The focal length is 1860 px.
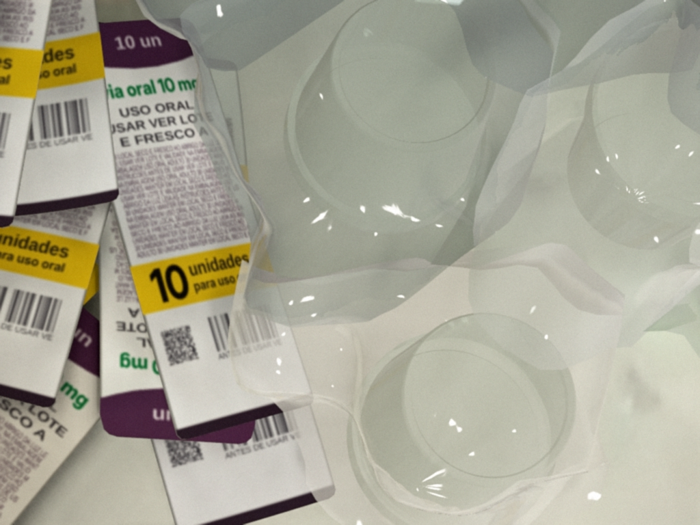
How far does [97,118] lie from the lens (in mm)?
432

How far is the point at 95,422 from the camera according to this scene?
44.7 centimetres

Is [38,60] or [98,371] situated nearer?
[38,60]

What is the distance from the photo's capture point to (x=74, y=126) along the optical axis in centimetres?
43.2

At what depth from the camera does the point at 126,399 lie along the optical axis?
0.447 meters

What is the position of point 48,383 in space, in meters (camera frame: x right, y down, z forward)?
(-0.070, 0.028, 0.432)

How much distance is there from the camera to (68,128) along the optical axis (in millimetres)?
432

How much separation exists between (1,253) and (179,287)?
1.71 inches

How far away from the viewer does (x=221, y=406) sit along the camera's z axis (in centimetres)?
45.0

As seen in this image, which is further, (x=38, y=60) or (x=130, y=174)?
(x=130, y=174)

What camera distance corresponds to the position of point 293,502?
461 mm

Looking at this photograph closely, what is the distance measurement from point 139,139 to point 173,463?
0.262ft

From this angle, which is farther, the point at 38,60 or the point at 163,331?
the point at 163,331

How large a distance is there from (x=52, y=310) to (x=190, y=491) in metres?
0.057

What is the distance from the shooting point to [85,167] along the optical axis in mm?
428

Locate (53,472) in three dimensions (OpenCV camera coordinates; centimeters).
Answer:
(-7.0, 5.0, 44.2)

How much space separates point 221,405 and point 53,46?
3.72 inches
